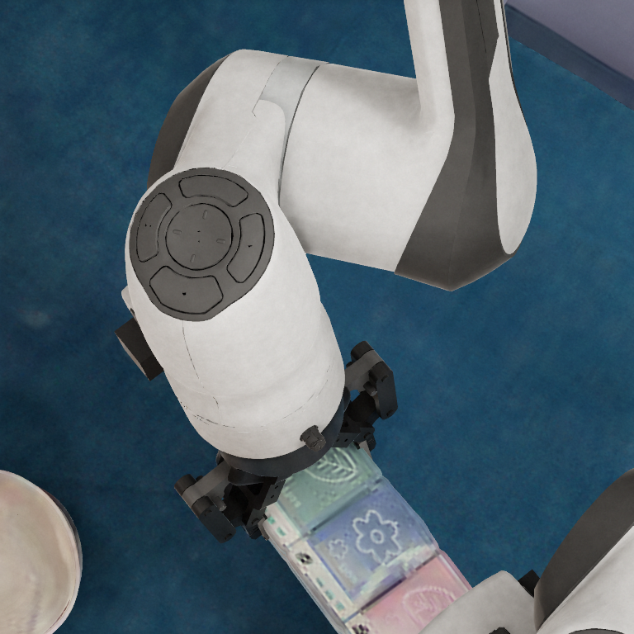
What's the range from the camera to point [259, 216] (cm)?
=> Roughly 98.1 cm.
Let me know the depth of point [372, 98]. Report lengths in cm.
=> Looks like 103.6 cm.
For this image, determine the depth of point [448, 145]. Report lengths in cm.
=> Depth: 100.7 cm.
